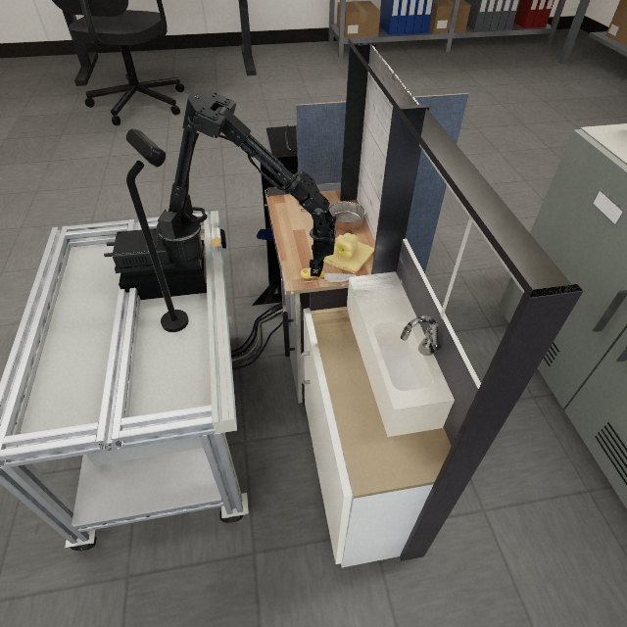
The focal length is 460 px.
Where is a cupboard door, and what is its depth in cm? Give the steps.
Location: (324, 437)
Edge pixels: (303, 319), (345, 539)
Size in the image = √((345 − 303)² + (539 − 319)²) = 224 px
Real size ≈ 49.1 cm
Depth = focal length × real size ÷ size in the image = 460 × 49.1 ÷ 224 = 100.8 cm
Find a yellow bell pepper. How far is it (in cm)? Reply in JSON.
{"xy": [342, 248], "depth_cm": 109.2}
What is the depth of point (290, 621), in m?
1.046
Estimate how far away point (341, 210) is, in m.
1.251
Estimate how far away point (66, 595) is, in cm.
108.0
